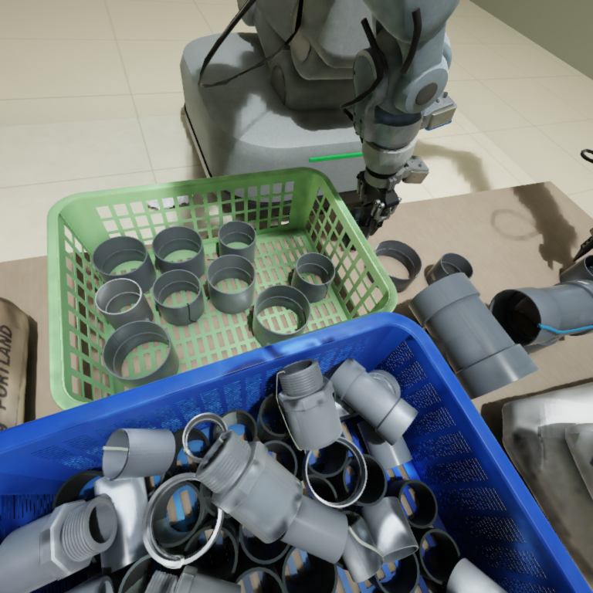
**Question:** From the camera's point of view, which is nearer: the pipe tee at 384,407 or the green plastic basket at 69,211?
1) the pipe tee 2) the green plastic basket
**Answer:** 1)

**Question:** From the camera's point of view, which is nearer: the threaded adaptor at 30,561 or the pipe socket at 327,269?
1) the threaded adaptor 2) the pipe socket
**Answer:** 1)

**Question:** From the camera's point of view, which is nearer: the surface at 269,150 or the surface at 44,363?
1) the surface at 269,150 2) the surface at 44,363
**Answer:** 2)

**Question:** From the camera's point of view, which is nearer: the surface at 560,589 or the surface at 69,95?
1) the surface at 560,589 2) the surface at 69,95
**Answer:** 1)

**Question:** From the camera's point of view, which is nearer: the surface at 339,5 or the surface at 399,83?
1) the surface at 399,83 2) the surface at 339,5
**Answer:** 1)

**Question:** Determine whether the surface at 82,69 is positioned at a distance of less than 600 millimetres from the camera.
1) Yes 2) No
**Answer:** 2)

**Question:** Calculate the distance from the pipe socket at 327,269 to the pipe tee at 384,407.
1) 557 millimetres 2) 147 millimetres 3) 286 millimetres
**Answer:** 3)

